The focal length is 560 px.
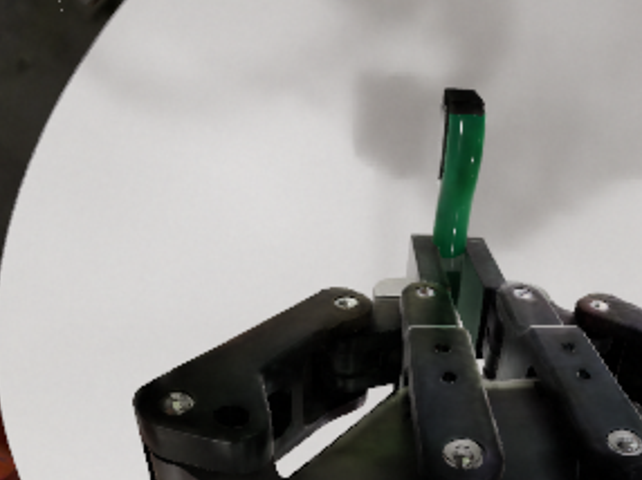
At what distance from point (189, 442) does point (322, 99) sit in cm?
14.9

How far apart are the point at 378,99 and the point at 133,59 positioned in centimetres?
9.8

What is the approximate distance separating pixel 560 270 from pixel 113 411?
9.19 inches

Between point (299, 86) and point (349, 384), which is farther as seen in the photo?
point (299, 86)

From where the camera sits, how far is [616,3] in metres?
0.176

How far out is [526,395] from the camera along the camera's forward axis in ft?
0.304

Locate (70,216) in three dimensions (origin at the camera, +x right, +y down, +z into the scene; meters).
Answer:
(-0.113, -0.008, 0.233)

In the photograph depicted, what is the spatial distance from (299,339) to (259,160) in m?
0.121

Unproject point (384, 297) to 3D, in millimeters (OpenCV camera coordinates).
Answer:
(16, 14, 136)

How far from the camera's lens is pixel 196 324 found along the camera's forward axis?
0.812 ft

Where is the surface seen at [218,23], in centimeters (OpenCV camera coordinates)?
(-4.0, -8.0, 19.5)

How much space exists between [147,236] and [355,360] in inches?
5.51

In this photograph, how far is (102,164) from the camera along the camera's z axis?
222 mm

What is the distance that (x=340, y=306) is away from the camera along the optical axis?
0.120m

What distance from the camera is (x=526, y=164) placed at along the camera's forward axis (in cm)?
20.5

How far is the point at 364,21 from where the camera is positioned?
19.0 cm

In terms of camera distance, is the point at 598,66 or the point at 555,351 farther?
the point at 598,66

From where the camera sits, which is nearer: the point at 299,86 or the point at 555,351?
the point at 555,351

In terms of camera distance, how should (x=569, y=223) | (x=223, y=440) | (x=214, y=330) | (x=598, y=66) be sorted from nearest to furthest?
(x=223, y=440) < (x=598, y=66) < (x=569, y=223) < (x=214, y=330)

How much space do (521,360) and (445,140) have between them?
0.063 metres

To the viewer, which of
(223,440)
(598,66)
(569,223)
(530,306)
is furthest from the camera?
(569,223)

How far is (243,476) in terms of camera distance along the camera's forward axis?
0.275ft

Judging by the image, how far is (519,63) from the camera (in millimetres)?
190
